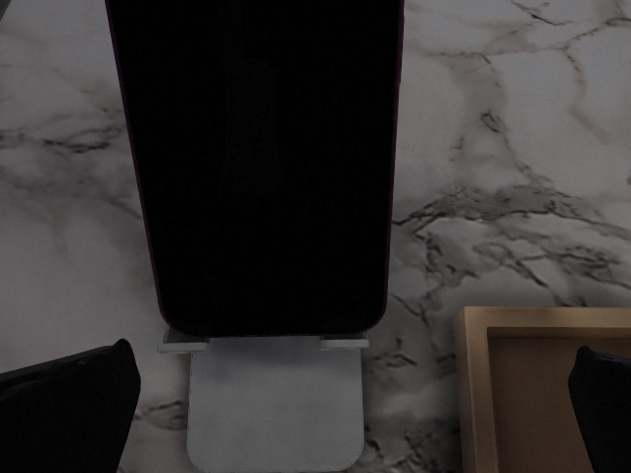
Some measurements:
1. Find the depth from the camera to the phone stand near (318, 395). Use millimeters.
255 mm
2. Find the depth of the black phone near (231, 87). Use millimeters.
166 mm
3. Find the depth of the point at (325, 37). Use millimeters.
159 mm
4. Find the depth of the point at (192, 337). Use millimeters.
214 mm
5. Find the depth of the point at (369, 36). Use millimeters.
159 mm
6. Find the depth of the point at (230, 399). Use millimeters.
255 mm
